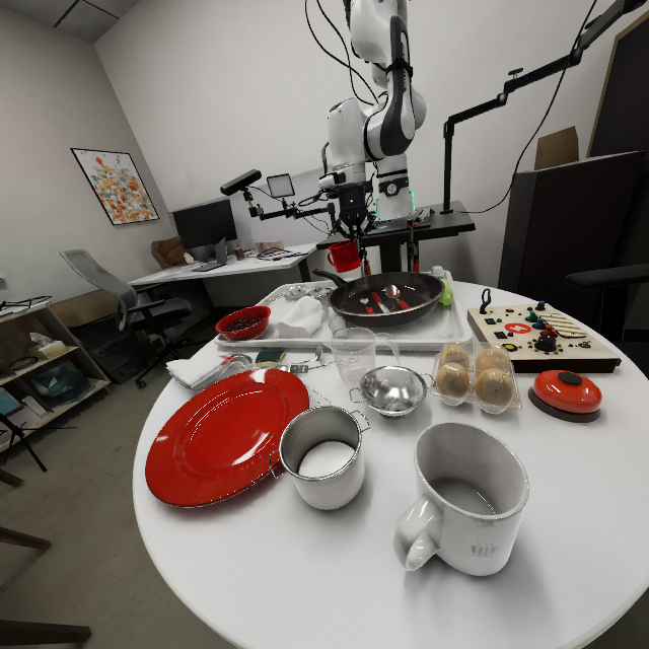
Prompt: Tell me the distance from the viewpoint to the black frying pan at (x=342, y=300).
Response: 753 millimetres

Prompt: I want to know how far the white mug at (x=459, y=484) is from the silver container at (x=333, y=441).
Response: 159 millimetres

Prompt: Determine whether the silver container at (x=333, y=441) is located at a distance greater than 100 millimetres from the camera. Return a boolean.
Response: true

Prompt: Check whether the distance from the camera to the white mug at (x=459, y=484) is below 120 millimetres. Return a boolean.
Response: false

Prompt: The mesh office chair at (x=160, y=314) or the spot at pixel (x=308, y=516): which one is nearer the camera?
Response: the spot at pixel (x=308, y=516)

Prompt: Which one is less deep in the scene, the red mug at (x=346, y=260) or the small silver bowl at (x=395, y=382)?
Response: the small silver bowl

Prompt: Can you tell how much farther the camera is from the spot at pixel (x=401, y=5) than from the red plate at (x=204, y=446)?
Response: 273 millimetres

